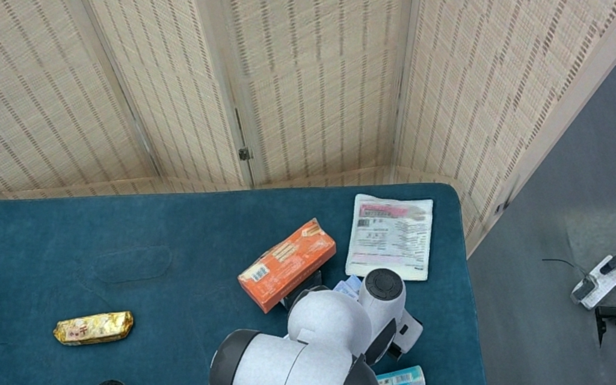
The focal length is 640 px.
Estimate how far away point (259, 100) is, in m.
1.505
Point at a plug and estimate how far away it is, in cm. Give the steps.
Position in the image: (586, 291)
Edges: (572, 300), (591, 280)
Size in the image = √((591 − 572)² + (300 − 280)²) = 28 px
True size ≈ 10.1 cm
Distance from the camera = focal length × true size / size in the image = 640 × 10.1 / 28 = 230.9 cm
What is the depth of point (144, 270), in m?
1.591
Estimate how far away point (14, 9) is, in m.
1.432
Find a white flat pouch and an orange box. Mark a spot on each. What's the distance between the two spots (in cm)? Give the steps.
White flat pouch: at (403, 249), depth ≈ 156.2 cm
Orange box: at (263, 277), depth ≈ 142.3 cm
Gap in the image plane ≈ 34.0 cm
Depth gap = 156.2 − 142.3 = 13.9 cm
Total distance = √(gap in the image plane² + depth gap²) = √(34.0² + 13.9²) = 36.7 cm
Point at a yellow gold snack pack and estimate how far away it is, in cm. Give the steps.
Position in the image: (89, 334)
Edges: (53, 333), (132, 324)
Size in the image = √((132 − 53)² + (333 − 324)²) = 80 px
True size ≈ 18.6 cm
Distance from the camera = focal length × true size / size in the image = 640 × 18.6 / 80 = 148.8 cm
